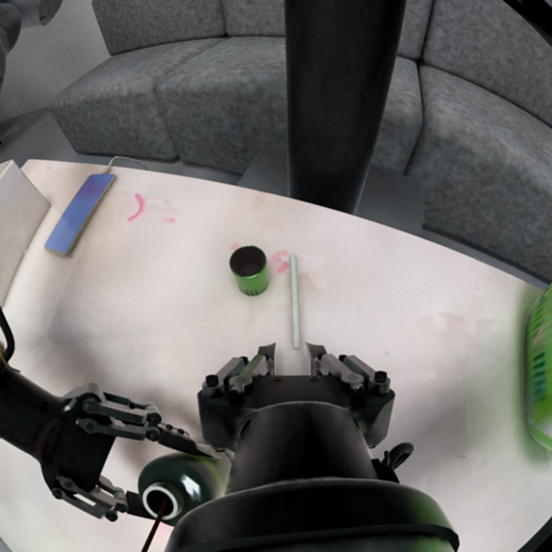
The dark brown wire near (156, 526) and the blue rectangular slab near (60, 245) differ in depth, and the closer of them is the dark brown wire.
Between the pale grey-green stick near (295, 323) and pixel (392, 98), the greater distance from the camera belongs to pixel (392, 98).
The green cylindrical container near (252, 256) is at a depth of 27.3 centimeters.
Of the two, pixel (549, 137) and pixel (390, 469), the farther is pixel (549, 137).
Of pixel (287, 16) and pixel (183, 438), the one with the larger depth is pixel (287, 16).
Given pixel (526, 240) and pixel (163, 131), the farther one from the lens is pixel (163, 131).
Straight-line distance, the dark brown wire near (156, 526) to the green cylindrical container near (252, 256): 24.6 centimeters.
